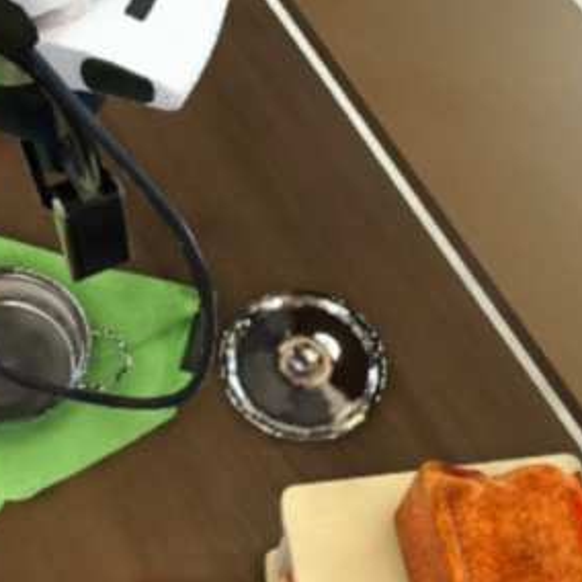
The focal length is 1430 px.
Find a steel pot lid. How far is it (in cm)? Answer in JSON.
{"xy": [277, 343], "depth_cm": 85.2}
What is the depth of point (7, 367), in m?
0.584
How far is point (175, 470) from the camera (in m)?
0.816
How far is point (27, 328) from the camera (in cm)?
84.9
